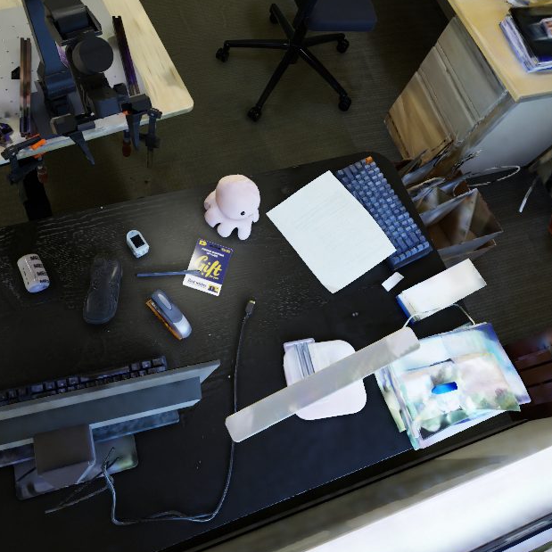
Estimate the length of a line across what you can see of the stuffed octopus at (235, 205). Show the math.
Real size: about 15.0 cm
Endpoints: (217, 230), (253, 182)
Size in pixels = sqrt((253 - 217)^2 + (230 - 182)^2) = 60 px
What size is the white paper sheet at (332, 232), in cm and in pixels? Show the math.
Real size: about 28.3 cm
Endpoints: (298, 190), (364, 272)
Size in pixels = sqrt((364 - 298)^2 + (272 - 190)^2) = 105 px
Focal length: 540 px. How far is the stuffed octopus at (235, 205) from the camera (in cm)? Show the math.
Distance from the camera = focal length * real size / size in pixels = 540 * 15.0 / 60 = 135.0 cm
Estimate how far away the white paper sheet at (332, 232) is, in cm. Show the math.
Distance from the camera = focal length * real size / size in pixels = 540 * 28.3 / 105 = 145.5 cm
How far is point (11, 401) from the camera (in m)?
1.11
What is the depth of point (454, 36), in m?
2.03
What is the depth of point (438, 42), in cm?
212.1
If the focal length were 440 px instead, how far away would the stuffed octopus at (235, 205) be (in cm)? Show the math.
Distance from the camera = focal length * real size / size in pixels = 440 * 15.0 / 60 = 110.0 cm
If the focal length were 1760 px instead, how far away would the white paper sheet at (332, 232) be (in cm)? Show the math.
Distance from the camera = focal length * real size / size in pixels = 1760 * 28.3 / 105 = 474.4 cm
